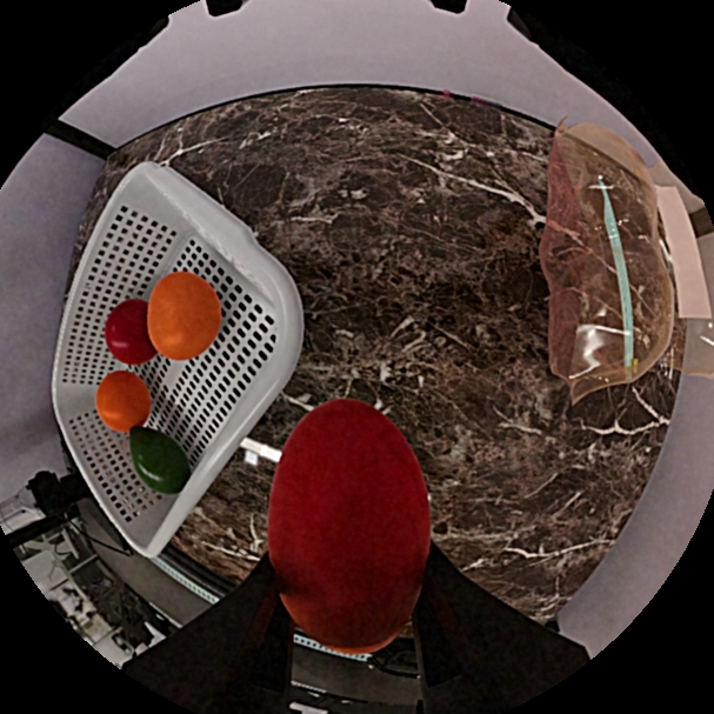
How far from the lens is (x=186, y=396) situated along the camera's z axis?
0.259m

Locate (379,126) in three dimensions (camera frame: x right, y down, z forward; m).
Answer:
(0.026, -0.241, 0.206)

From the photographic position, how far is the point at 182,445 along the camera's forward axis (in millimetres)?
266

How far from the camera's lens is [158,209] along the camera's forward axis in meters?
0.192

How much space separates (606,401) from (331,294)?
296 mm

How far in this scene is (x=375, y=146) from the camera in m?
0.209

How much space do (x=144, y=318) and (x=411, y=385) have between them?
263 mm

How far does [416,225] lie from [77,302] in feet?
1.204

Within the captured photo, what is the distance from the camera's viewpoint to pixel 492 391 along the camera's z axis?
0.207m

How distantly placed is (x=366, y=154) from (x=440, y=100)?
0.412 ft

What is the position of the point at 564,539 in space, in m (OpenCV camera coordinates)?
(0.247, 0.214, 0.195)

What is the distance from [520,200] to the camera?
0.190m

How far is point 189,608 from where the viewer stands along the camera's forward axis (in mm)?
314

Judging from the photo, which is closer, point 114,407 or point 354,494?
point 354,494

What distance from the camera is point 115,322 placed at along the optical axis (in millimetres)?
183

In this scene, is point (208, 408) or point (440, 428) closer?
point (440, 428)

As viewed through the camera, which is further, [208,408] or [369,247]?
[208,408]

